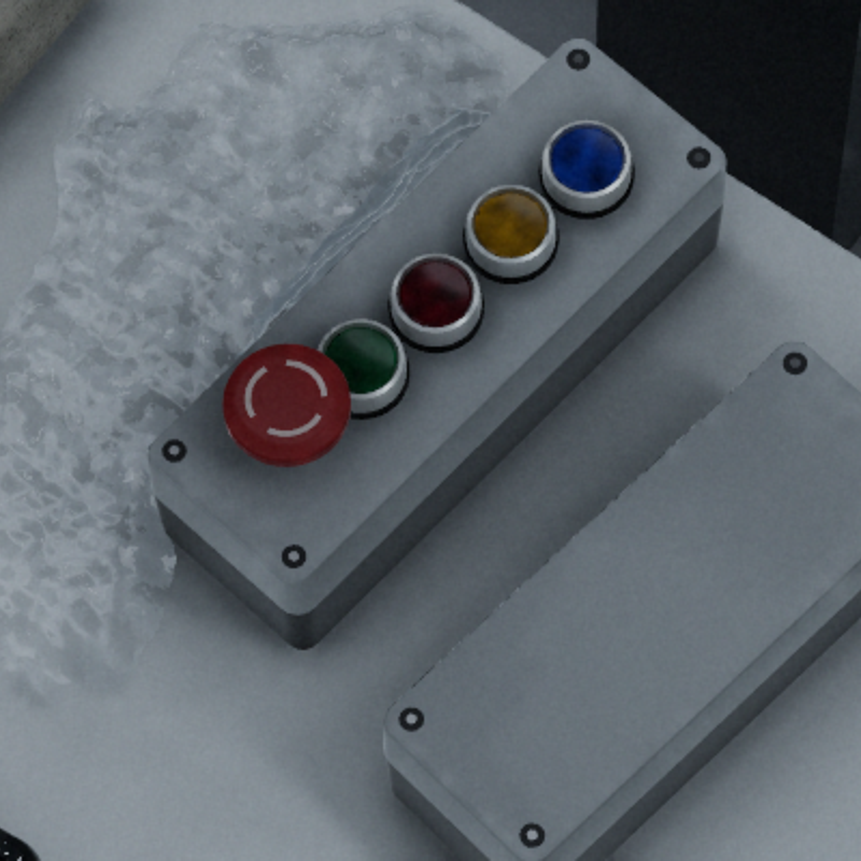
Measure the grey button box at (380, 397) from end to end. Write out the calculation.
Physical size ≈ 21.6 cm
Edges: (206, 570), (673, 110)
Size in the image = sqrt((673 - 206)^2 + (570 - 110)^2) = 656 px
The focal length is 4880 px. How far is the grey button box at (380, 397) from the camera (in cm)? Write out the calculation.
Depth = focal length * physical size / size in the image = 4880 * 21.6 / 656 = 160.7 cm
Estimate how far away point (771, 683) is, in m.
1.57
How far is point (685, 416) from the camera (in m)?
1.63
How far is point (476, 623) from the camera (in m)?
1.61
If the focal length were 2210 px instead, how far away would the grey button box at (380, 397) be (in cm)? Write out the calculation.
Depth = focal length * physical size / size in the image = 2210 * 21.6 / 656 = 72.8 cm
